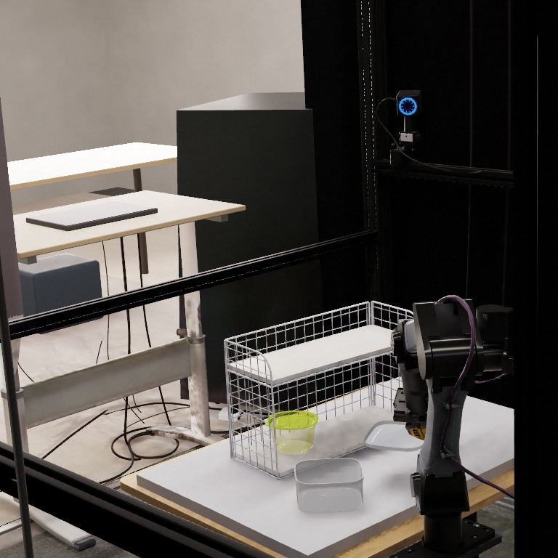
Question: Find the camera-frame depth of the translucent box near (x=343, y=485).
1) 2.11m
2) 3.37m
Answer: 1

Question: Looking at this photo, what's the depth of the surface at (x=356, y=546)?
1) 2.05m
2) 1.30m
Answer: 1

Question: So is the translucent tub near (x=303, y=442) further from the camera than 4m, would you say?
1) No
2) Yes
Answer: 1

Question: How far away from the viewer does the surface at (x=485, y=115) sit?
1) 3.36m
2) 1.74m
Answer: 1

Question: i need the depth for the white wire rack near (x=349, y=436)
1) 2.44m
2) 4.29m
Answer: 1

